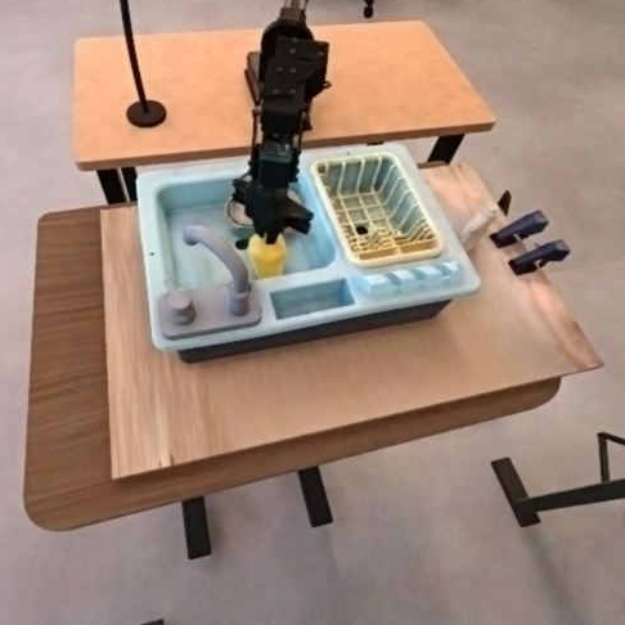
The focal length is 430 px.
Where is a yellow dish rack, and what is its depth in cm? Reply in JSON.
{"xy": [394, 257], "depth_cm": 52.4}
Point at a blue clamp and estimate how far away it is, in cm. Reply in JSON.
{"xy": [527, 261], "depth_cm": 62.0}
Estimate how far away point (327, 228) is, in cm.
55.6
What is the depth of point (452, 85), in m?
0.91
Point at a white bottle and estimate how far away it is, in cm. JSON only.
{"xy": [484, 215], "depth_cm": 57.9}
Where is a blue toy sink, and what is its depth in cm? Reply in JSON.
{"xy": [188, 229], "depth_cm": 42.7}
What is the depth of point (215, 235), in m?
0.41
